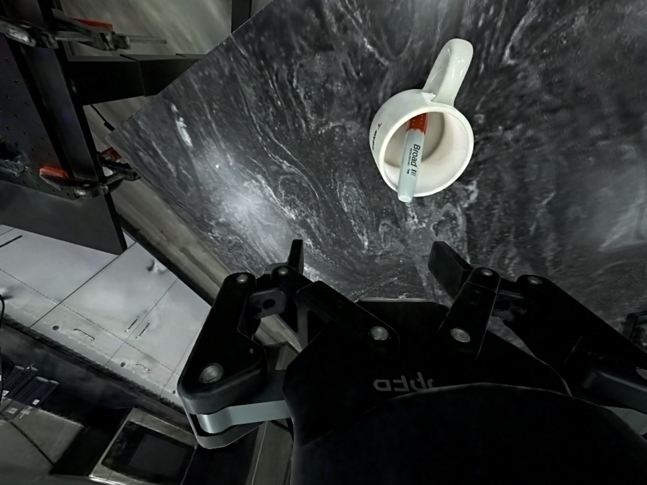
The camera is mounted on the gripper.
The image puts the surface at (488, 113) at a depth of 0.294 m.
The marker seen at (405, 177) has a depth from the camera of 0.248 m.
The surface at (332, 6) is at a depth of 0.252 m.
Between the marker seen at (405, 177) and the surface at (316, 469), the distance is 0.249 m.
The scene depth at the surface at (292, 410) is 0.063 m.
Behind the surface at (316, 469), at a greater camera distance, sits the surface at (134, 39), by 0.348 m.
Seen from the camera, the surface at (206, 12) lies further off than the surface at (201, 212) by about 0.565 m.
